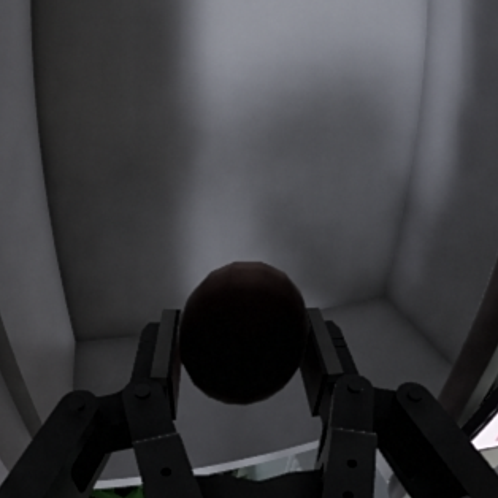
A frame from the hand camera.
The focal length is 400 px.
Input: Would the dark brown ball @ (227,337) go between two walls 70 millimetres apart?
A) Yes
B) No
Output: A) Yes
